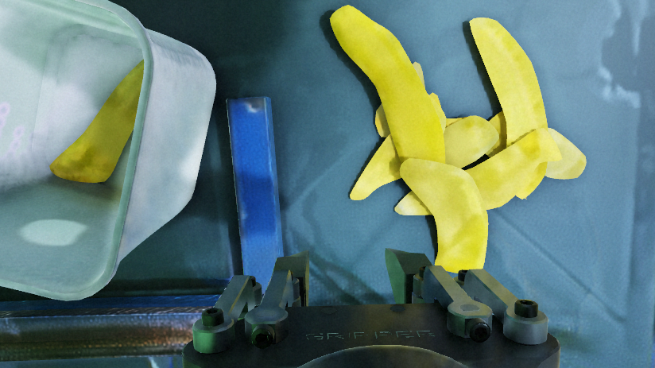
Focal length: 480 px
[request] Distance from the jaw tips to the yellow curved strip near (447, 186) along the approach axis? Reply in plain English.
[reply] The forward distance from the fingertips along the gripper's pointing direction to the yellow curved strip near (447, 186) is 3.5 inches.
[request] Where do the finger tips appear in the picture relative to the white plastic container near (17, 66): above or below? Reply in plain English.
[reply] In the picture, the finger tips are below the white plastic container near (17, 66).
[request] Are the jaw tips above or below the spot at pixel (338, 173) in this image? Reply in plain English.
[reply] In the image, the jaw tips are below the spot at pixel (338, 173).
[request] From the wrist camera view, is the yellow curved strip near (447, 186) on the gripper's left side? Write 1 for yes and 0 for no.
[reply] 0
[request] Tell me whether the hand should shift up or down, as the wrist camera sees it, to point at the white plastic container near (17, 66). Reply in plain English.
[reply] Per the wrist feed, pointing the jaws at the white plastic container near (17, 66) needs a move up.
